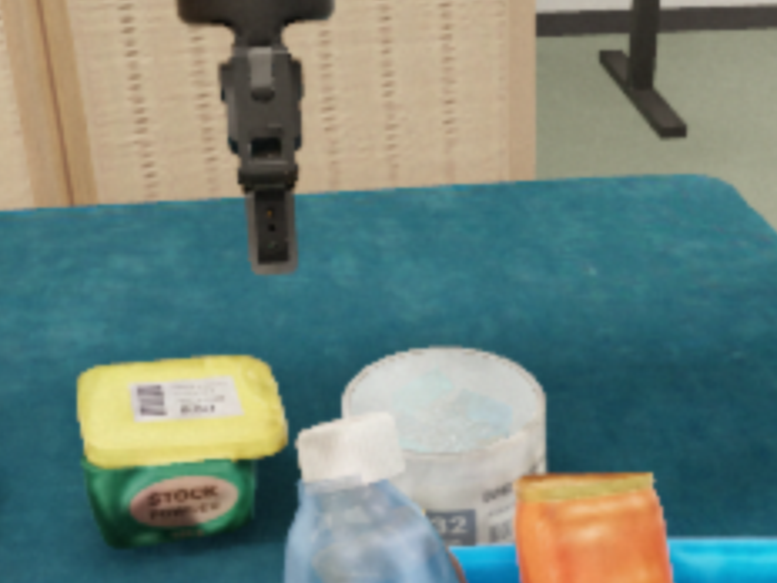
How wide should I open the fingers to get around the yellow box at column 152, row 467? Answer in a sentence.
=> A gripper closing on the yellow box at column 152, row 467 needs an opening of about 95 mm.
Looking at this photo, what's the depth of the yellow box at column 152, row 467? Answer in a sentence.
=> In this image, the depth of the yellow box at column 152, row 467 is roughly 599 mm.
